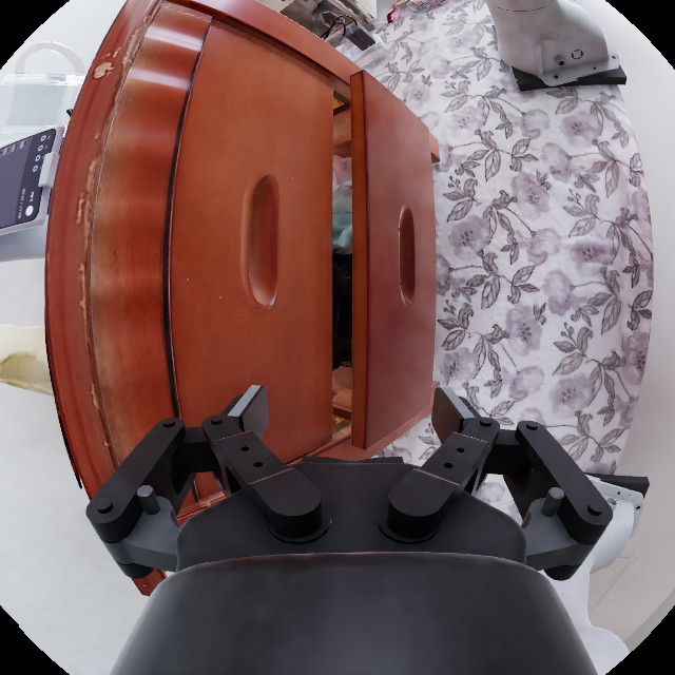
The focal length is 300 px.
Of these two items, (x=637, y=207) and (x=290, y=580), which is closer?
(x=290, y=580)

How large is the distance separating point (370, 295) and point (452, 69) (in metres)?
0.526

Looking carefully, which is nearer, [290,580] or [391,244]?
[290,580]

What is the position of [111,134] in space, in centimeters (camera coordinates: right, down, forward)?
(-13.0, -11.7, 10.7)

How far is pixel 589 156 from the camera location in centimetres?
27.1

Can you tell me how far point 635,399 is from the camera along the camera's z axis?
0.893ft

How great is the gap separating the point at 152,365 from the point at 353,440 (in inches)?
7.66

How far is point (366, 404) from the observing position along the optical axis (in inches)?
10.26

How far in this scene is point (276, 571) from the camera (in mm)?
23

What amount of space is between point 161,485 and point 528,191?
1.706ft

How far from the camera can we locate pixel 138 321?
14.4cm

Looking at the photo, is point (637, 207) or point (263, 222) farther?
point (637, 207)

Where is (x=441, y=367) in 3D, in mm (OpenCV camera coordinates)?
(178, 52, 487)

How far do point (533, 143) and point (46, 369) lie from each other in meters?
0.620

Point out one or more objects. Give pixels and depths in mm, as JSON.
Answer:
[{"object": "reddish-brown wooden nightstand", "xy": [103, 355], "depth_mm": 128}]

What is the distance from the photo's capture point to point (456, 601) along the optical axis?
0.061ft

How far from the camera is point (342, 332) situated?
30.4 cm

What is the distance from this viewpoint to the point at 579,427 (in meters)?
0.335
